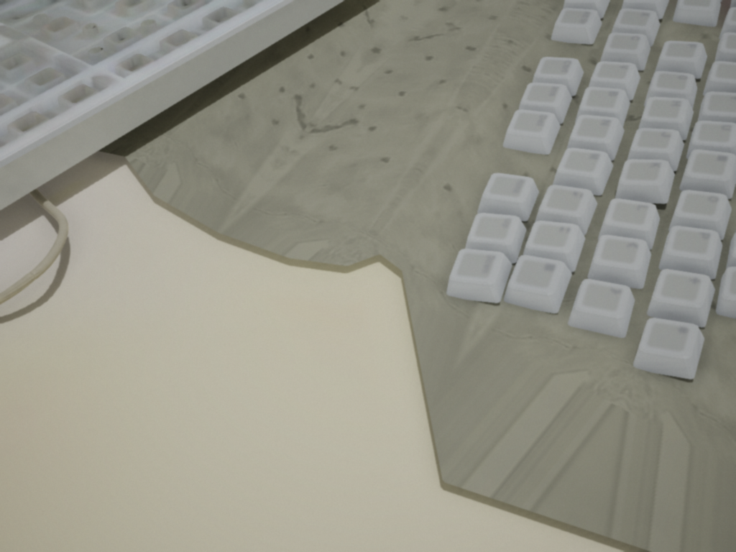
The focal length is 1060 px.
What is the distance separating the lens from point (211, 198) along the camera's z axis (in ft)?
1.123

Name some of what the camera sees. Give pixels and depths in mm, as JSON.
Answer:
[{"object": "white keycap", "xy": [538, 294], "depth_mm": 296}]

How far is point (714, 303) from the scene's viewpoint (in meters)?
0.298

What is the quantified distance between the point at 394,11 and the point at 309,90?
0.060 meters

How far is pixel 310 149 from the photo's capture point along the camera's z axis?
35.8cm

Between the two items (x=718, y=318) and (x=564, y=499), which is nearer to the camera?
(x=564, y=499)

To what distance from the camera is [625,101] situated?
359 mm

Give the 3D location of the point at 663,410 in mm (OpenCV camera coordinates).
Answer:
(76, 35, 273)

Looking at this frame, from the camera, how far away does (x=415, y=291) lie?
12.11 inches

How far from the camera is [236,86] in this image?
386 mm

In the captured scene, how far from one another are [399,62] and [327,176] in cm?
6.9

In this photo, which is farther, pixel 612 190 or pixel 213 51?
pixel 213 51

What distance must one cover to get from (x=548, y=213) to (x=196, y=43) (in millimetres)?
136

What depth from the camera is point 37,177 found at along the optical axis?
13.17 inches

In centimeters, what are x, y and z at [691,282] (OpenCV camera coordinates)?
(9.0, 0.2, 29.5)

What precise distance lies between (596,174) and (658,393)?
0.269 ft

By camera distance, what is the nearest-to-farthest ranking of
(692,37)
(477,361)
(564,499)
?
(564,499)
(477,361)
(692,37)

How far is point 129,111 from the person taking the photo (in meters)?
0.350
